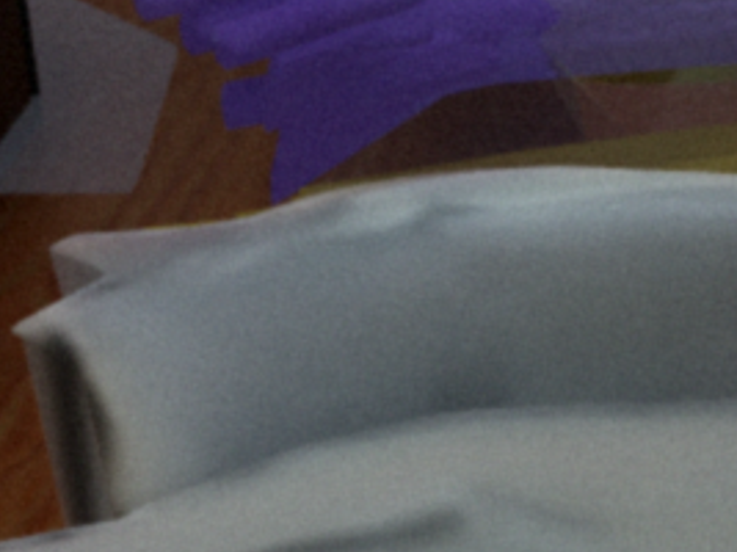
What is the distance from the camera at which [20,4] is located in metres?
0.877

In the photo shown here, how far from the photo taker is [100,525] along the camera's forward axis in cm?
67.9

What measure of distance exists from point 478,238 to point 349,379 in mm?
24

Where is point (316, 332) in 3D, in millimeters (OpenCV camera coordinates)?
(-6, 7, 680)

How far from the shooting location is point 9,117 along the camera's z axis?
86.9cm

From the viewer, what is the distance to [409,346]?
0.679 m

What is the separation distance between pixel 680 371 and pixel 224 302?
0.182 feet

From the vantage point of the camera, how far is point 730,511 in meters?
0.652

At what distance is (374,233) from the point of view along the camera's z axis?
0.678 meters

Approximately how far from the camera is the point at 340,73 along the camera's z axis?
0.743 m

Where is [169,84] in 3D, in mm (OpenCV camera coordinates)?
(-31, -30, 898)

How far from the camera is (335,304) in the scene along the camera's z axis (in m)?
0.679

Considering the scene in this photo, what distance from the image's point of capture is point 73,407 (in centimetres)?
68.8

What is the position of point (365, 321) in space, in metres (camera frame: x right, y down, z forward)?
(0.000, 0.005, 0.679)

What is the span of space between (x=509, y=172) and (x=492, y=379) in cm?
2.6
